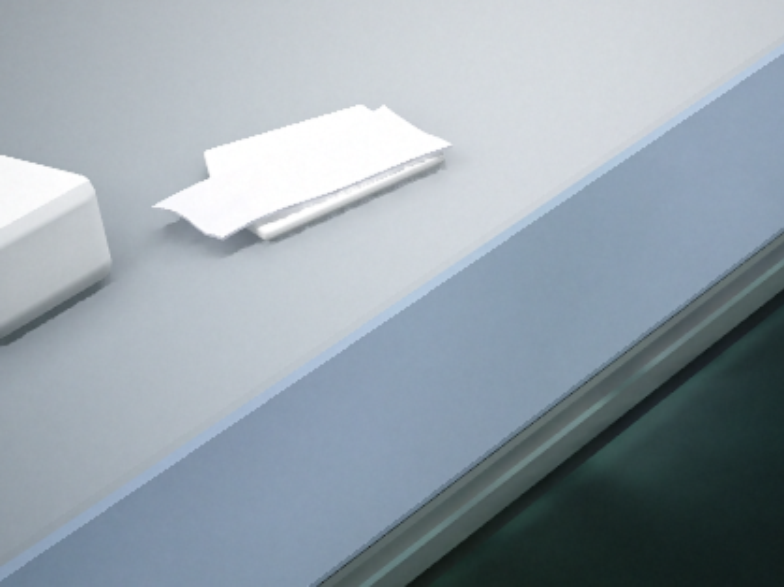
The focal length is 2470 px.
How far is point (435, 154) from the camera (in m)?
0.45
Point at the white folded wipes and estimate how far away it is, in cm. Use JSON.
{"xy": [330, 171], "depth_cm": 45.1}
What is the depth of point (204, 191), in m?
0.45
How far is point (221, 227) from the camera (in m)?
0.44
